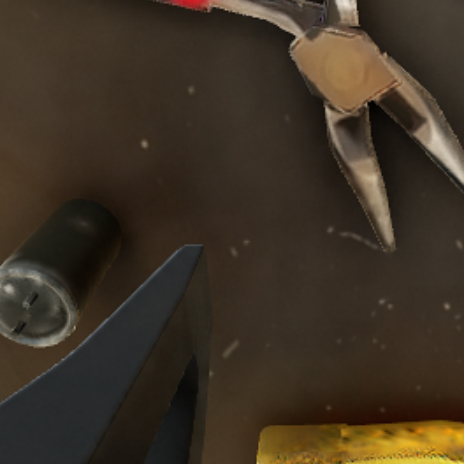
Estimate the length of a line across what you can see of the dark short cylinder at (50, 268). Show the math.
Real span ≈ 1.6 cm
Endpoints: (23, 241), (87, 303)
Span in the image = √((87 − 23)² + (303 − 241)²) = 89 px
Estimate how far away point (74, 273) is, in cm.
12.3
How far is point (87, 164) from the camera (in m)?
0.143
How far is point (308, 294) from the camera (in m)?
0.153
